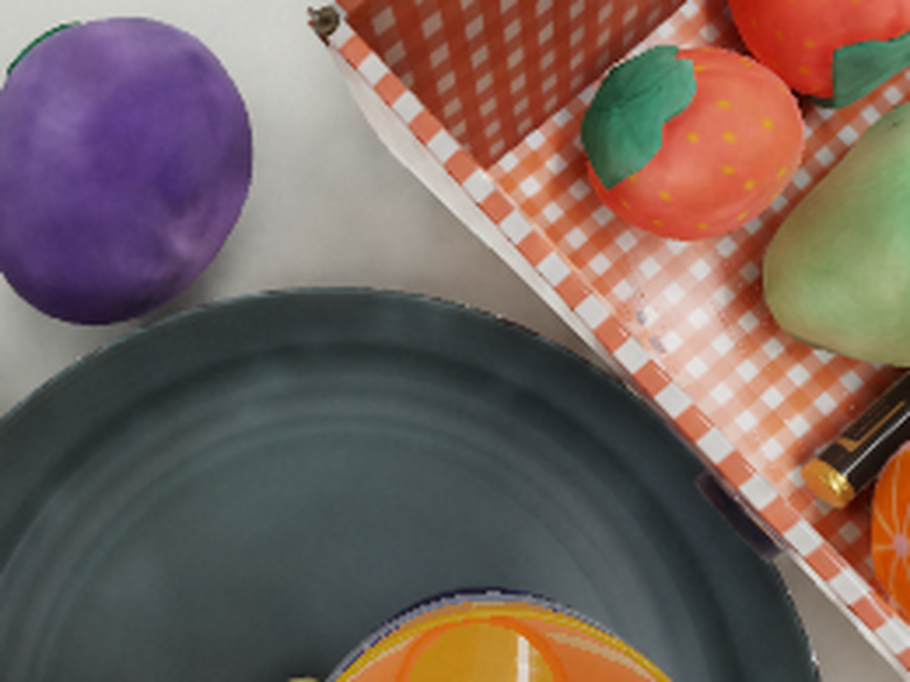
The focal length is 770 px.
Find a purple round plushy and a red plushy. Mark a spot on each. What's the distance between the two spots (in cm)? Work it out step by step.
Purple round plushy: pixel (162, 138), depth: about 19.0 cm
Red plushy: pixel (705, 113), depth: about 18.7 cm
Offset across the image: about 13.4 cm
Depth offset = 19.0 - 18.7 = 0.3 cm
Total distance = sqrt(offset across the image^2 + depth offset^2) = sqrt(13.4^2 + 0.3^2) = 13.4 cm
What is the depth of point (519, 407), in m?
0.227
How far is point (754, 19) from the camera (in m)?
0.217
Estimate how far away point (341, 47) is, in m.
0.150
